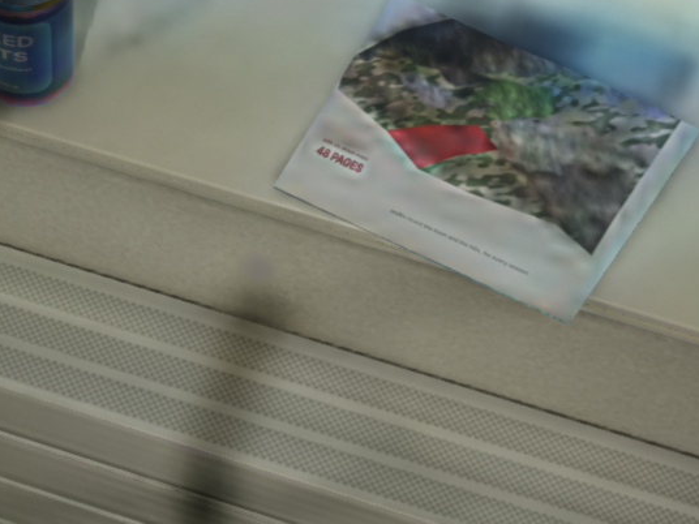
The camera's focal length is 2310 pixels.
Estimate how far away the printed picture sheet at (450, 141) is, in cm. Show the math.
Real size ≈ 23.8 cm
Opposite edges: (335, 88), (636, 227)
Size in pixels = √((636 − 335)² + (227 − 88)²) = 332 px
Depth = focal length × real size ÷ size in pixels = 2310 × 23.8 ÷ 332 = 165.6 cm
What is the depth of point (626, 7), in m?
1.754
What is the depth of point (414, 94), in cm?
168.4
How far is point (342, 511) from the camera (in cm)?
168.1
